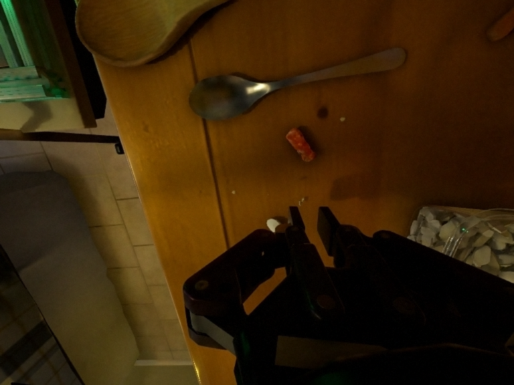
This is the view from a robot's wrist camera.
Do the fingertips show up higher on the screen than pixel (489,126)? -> no
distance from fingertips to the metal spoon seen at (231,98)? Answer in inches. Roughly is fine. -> 5
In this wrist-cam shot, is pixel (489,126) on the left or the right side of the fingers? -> right
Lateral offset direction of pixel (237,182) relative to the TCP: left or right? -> left
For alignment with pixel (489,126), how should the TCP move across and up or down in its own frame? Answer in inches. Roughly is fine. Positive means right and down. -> (6, -3)
